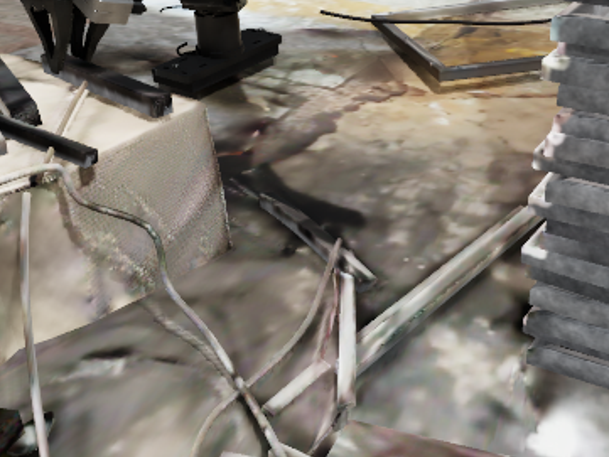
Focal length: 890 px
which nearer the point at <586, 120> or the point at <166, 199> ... The point at <586, 120>
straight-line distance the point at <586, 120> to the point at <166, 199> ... 397 millimetres
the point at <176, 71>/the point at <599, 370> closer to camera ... The point at <599, 370>
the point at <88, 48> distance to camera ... 915 millimetres
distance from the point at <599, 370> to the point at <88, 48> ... 585 millimetres
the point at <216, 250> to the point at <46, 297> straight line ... 180 millimetres
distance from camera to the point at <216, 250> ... 887 millimetres
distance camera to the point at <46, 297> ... 775 millimetres
